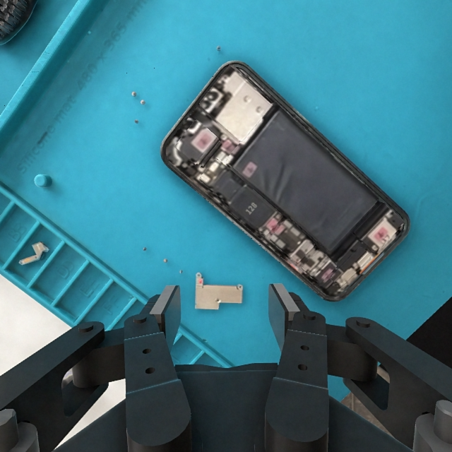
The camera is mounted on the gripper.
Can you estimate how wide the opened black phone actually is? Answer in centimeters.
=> around 7.3 cm
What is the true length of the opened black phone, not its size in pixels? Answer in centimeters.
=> around 15.0 cm
